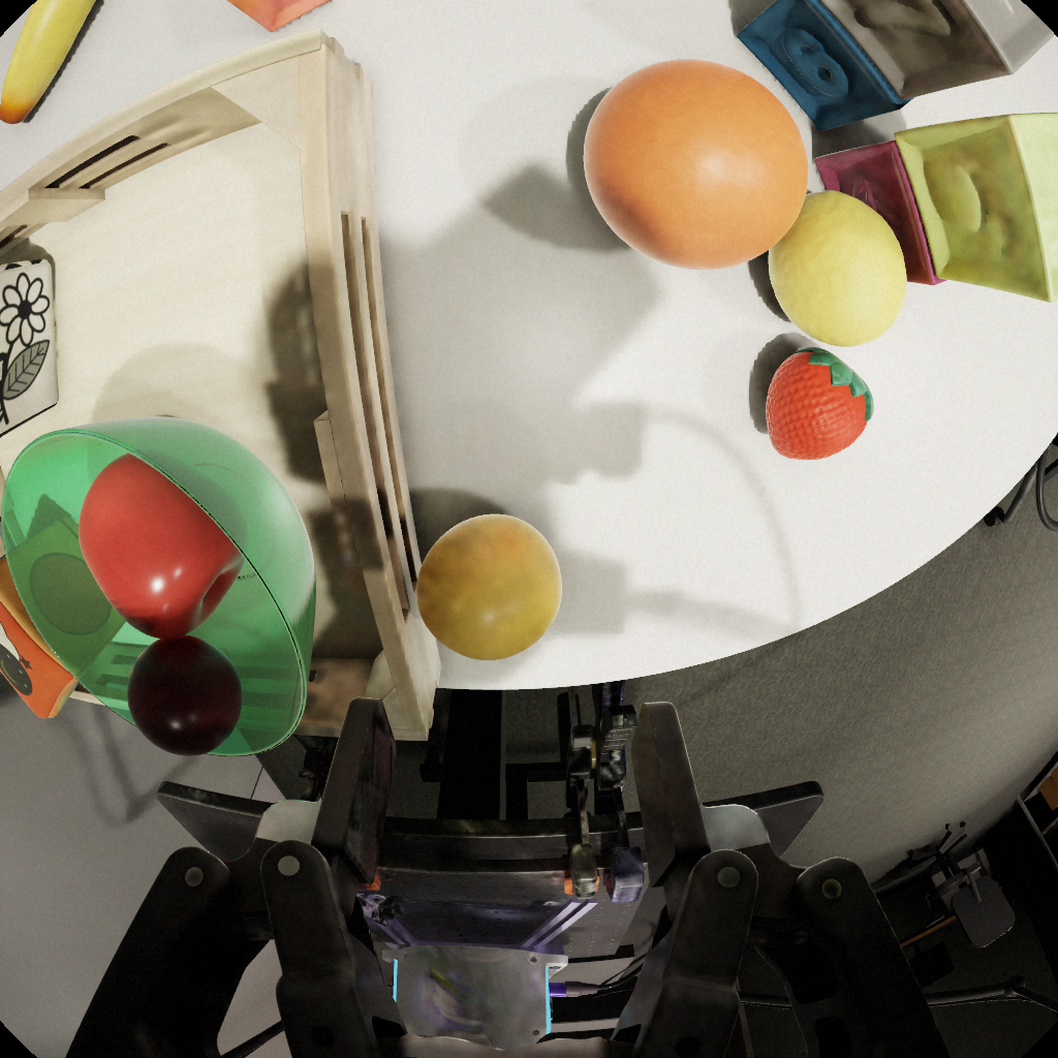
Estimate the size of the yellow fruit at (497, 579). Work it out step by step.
Real size ~ 5.8 cm
Edges: (438, 639), (542, 535)
Apparent size = sqrt((542 - 438)**2 + (639 - 535)**2) = 147 px
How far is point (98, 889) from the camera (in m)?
0.605
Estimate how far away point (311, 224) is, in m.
0.114
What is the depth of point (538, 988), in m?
0.319
